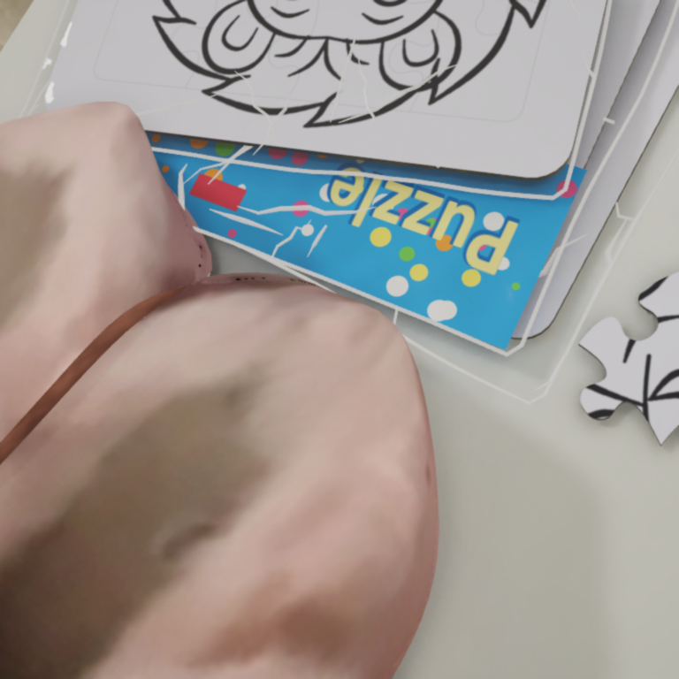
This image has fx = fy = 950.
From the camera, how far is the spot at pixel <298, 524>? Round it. approximately 17 centimeters
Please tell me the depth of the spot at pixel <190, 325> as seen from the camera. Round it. approximately 21 centimeters
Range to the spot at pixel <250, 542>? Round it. approximately 17 centimeters
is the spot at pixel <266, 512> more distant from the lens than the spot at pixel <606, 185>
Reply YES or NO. NO
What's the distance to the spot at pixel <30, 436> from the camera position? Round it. approximately 22 centimeters
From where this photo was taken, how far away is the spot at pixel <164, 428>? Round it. approximately 20 centimeters
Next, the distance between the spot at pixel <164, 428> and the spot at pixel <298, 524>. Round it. approximately 5 centimeters
